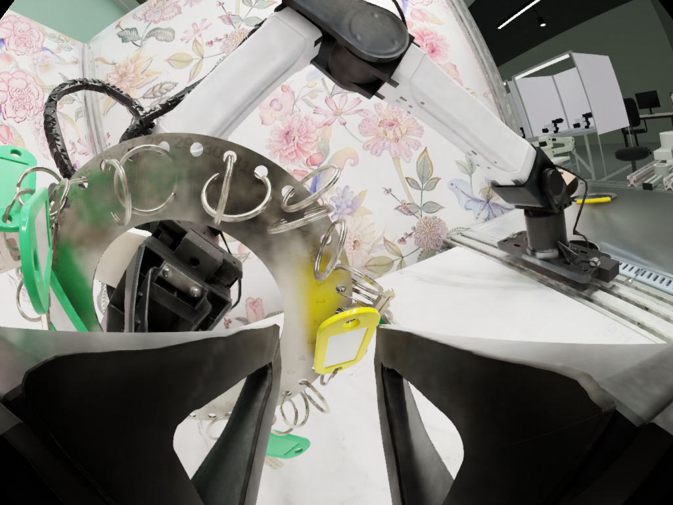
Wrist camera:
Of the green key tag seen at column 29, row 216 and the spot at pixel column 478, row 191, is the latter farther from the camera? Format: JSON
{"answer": true}
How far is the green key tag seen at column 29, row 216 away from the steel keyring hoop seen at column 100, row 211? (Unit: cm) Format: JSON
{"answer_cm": 4.8}
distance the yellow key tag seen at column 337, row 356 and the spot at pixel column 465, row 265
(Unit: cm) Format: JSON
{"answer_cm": 42.3}
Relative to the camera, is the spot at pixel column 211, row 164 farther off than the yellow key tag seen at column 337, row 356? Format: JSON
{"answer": false}
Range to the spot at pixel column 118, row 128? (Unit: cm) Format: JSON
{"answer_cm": 52.1}
